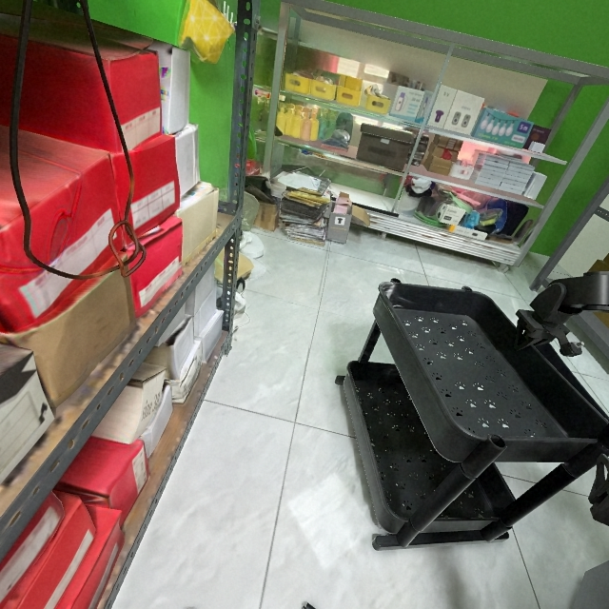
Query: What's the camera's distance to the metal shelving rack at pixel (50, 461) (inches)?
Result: 12.0
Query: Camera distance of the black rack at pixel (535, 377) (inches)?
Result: 30.1
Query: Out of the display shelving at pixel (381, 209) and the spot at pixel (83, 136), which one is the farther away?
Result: display shelving at pixel (381, 209)
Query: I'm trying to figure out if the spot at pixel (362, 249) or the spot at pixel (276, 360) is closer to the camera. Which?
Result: spot at pixel (276, 360)
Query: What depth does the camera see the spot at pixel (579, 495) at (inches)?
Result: 38.0
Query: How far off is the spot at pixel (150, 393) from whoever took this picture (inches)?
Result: 25.9
